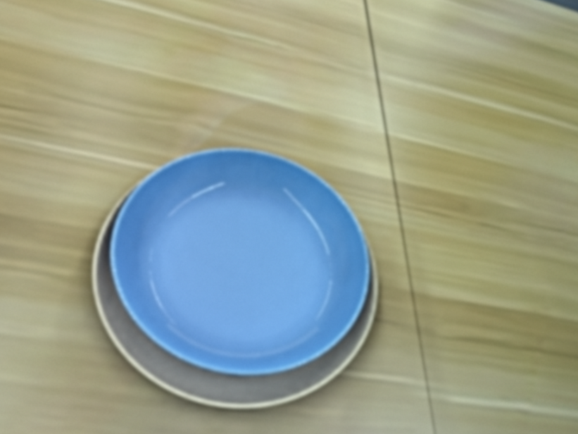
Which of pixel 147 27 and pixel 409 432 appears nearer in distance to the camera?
pixel 409 432

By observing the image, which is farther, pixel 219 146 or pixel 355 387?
pixel 219 146

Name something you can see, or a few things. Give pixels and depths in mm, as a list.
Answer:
- blue plate (201, 223): 329 mm

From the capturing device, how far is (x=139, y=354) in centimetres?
25.4

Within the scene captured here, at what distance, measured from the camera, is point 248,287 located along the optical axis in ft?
1.002

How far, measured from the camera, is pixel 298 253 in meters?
0.335

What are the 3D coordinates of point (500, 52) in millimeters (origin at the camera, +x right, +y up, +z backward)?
(406, 315, -718)

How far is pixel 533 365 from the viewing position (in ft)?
1.109

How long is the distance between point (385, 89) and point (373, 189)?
20.0cm

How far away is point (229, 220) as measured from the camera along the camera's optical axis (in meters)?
0.338

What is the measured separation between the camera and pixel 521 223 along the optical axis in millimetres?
444

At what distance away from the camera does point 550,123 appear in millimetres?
603

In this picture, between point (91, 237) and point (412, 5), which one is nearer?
point (91, 237)

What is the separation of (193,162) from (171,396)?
18.1cm

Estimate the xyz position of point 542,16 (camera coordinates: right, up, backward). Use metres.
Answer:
(0.616, 0.487, -0.906)

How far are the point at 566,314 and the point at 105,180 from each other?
0.460m

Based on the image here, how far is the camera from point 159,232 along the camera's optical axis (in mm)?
314

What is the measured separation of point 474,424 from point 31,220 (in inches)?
14.83
